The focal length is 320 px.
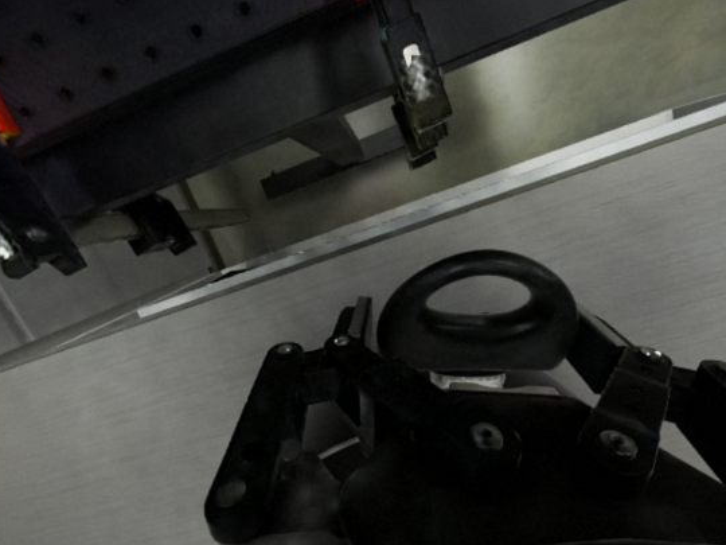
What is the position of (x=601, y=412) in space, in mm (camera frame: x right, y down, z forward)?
(54, 32, 71)

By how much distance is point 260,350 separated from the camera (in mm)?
253

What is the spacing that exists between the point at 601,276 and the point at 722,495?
18.9cm

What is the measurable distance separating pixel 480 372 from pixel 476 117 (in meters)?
1.087

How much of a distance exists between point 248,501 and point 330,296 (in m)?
0.178

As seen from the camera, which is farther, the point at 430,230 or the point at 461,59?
the point at 430,230

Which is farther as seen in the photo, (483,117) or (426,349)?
(483,117)

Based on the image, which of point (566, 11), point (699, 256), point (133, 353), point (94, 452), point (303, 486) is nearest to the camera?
point (303, 486)

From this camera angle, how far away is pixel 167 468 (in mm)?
288

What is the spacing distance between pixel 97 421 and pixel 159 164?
0.238 metres

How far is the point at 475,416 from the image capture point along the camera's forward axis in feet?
0.229

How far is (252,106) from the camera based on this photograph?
0.174 meters

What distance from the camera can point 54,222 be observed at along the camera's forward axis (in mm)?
176

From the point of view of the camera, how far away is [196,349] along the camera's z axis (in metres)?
0.257

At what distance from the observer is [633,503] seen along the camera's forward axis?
0.199 ft

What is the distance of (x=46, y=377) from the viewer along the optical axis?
27.3 cm

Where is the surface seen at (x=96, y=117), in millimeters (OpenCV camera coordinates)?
(-140, -81, 176)

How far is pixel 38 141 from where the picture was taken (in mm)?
180

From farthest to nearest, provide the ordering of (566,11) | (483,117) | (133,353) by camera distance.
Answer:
(483,117)
(133,353)
(566,11)

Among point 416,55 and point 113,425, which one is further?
point 113,425

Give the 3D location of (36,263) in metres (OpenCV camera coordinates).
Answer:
(-0.157, -0.004, 0.161)

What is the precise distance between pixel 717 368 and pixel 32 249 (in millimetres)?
277

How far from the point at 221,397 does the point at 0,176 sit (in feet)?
0.625
